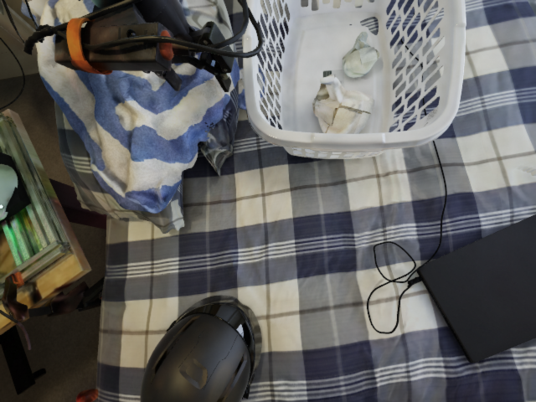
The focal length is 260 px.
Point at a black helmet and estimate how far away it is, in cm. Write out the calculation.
Position in the image: (210, 347)
Edges: (155, 348), (261, 348)
Apparent size = 261 - 155 = 106 px
True size ≈ 22.9 cm
Distance = focal length * true size / apparent size = 260 * 22.9 / 106 = 56.2 cm
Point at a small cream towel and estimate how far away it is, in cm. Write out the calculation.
Position in the image: (332, 103)
Edges: (315, 97), (366, 123)
Apparent size = sqrt((366 - 315)^2 + (123 - 97)^2) = 57 px
True size ≈ 15.1 cm
Distance = focal length * true size / apparent size = 260 * 15.1 / 57 = 68.9 cm
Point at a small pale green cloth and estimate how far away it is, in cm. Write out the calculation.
Position in the image: (358, 56)
Edges: (350, 49), (372, 65)
Apparent size = sqrt((372 - 350)^2 + (65 - 49)^2) = 27 px
True size ≈ 7.8 cm
Distance = focal length * true size / apparent size = 260 * 7.8 / 27 = 75.1 cm
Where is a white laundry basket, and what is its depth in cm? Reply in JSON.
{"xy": [325, 43], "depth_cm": 80.4}
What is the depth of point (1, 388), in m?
1.344
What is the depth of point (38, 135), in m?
1.729
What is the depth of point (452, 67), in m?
0.478
